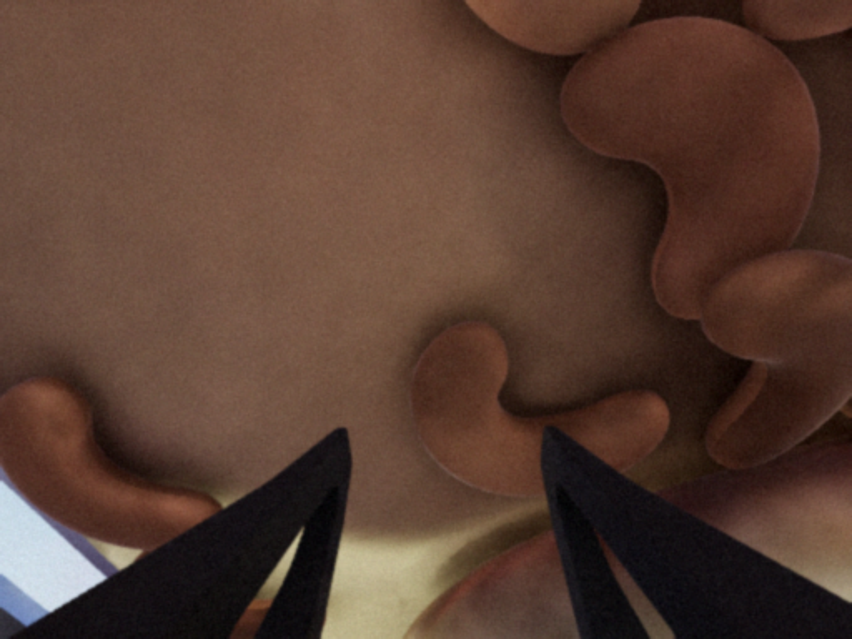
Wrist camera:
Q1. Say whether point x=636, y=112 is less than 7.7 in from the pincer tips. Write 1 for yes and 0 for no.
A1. 1

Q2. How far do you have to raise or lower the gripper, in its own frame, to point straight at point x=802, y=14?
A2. up by 4.0 in

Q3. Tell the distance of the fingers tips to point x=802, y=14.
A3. 5.0 in

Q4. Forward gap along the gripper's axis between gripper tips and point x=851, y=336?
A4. 0.2 in

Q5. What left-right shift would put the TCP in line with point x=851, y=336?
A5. right by 4.1 in

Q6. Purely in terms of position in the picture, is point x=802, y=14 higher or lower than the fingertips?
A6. higher

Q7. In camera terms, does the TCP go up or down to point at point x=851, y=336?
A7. up

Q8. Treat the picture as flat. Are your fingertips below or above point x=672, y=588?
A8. above

